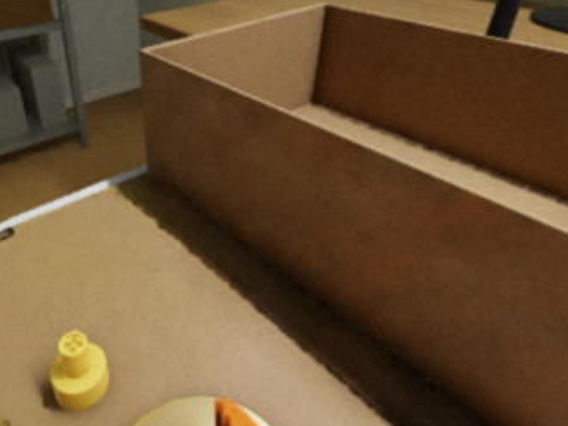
From the look of it, the spot at pixel [208, 287] is 259 mm from the camera.
From the look of it, the spot at pixel [468, 75] is 367 mm from the camera.
From the look of it, the spot at pixel [99, 387] is 194 mm from the camera.
From the look of it, the spot at pixel [78, 106] is 1534 mm from the camera.
From the look of it, the spot at pixel [273, 271] is 276 mm from the camera.
From the look of it, the spot at pixel [306, 75] is 440 mm from the camera.
Going straight from the spot at pixel [334, 369] to the spot at pixel [99, 387] covers 111 mm.
From the viewpoint of this photo, the spot at pixel [334, 369] is 234 mm away.
